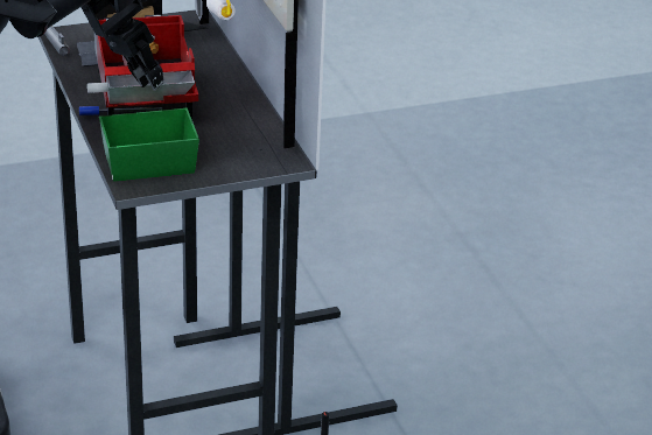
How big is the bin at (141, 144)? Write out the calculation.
Real span ≈ 18.1 cm
Edge pixels: (105, 149), (199, 139)
Span in pixels = √((199 - 105)² + (149 - 139)²) = 95 px
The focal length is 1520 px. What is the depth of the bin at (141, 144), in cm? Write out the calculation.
Depth = focal length · real span / span in pixels = 1520 · 18.1 / 95 = 289.6 cm
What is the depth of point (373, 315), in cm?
403.7
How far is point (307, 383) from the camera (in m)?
3.80
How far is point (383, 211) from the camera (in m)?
4.46
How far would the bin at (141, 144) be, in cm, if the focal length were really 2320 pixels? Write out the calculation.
Depth = focal length · real span / span in pixels = 2320 · 18.1 / 95 = 442.0 cm
